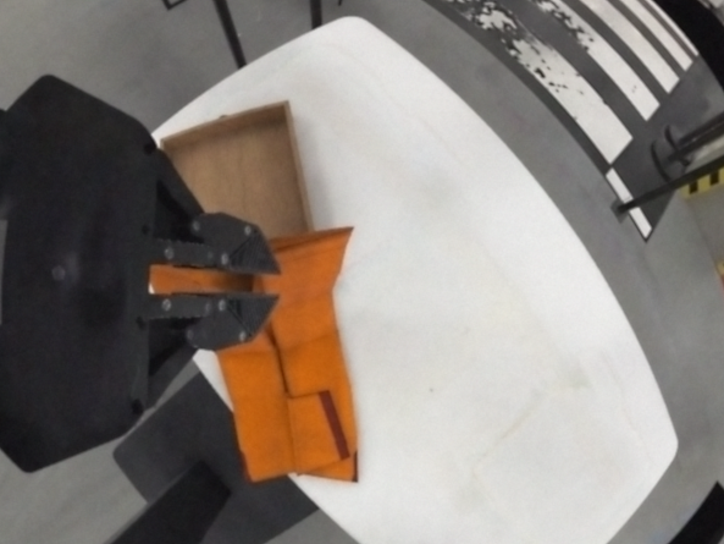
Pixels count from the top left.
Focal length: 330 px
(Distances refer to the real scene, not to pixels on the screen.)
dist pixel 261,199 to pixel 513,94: 1.54 m
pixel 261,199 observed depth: 0.46 m
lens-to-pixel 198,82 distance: 1.32 m
